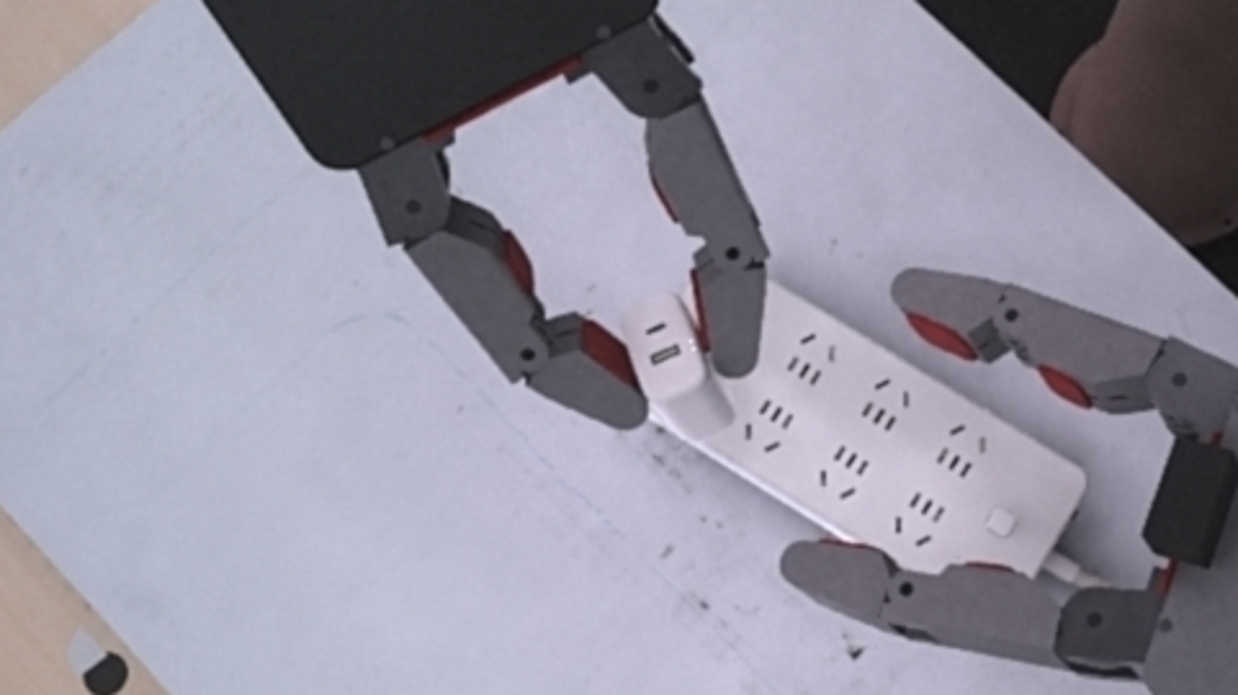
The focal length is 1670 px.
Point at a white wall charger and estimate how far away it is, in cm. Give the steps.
Pixel: (657, 343)
Opposite edges: (642, 301), (710, 437)
Size in the image = √((710 − 642)² + (437 − 301)²) = 152 px
True size ≈ 6.7 cm
Depth = focal length × true size / size in the image = 1670 × 6.7 / 152 = 73.6 cm
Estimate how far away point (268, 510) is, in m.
0.813
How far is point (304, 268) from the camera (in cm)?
83.9
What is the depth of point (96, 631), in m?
0.816
